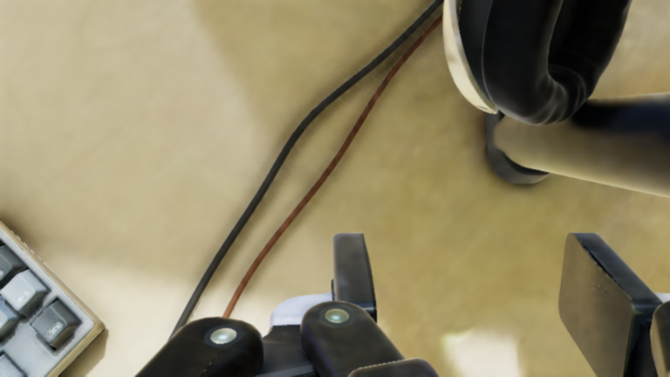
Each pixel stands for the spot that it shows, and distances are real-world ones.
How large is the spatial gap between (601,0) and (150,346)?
0.969 feet

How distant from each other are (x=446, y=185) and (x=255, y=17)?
15.6cm

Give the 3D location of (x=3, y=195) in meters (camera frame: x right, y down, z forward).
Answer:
(-0.191, 0.004, 0.415)

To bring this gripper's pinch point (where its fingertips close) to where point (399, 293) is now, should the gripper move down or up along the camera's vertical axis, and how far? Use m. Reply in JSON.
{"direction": "down", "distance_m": 0.044}

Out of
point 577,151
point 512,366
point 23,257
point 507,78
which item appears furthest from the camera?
point 512,366

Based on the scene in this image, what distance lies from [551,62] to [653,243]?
179mm

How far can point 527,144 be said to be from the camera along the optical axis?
0.37 meters

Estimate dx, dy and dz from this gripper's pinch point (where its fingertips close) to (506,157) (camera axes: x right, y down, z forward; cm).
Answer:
(6.9, -3.6, 24.4)

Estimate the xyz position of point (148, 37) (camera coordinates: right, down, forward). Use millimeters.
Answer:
(-113, -91, 435)

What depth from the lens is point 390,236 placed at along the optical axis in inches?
16.85

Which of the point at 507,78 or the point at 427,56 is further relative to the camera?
the point at 427,56

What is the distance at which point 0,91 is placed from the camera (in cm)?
42.4

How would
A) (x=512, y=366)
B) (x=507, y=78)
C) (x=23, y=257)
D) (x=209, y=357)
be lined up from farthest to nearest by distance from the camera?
(x=512, y=366) → (x=23, y=257) → (x=507, y=78) → (x=209, y=357)

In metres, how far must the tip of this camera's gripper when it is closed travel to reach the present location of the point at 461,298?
0.27

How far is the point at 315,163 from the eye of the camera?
431 millimetres

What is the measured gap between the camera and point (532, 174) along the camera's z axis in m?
0.41

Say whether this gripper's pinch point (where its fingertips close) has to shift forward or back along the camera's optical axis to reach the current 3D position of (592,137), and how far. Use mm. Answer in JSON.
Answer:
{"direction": "forward", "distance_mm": 122}

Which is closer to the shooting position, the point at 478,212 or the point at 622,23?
the point at 622,23

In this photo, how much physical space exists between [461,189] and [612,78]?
12.2 cm

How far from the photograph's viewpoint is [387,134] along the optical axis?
43.7 cm

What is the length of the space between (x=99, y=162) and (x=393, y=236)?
0.18 metres

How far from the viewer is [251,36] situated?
440 mm

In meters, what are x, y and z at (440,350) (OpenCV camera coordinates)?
(0.062, 0.094, 0.420)

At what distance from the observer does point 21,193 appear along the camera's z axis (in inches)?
16.37

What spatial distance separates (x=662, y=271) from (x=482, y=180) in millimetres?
122

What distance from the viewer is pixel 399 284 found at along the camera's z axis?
0.42m

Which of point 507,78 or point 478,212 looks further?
point 478,212
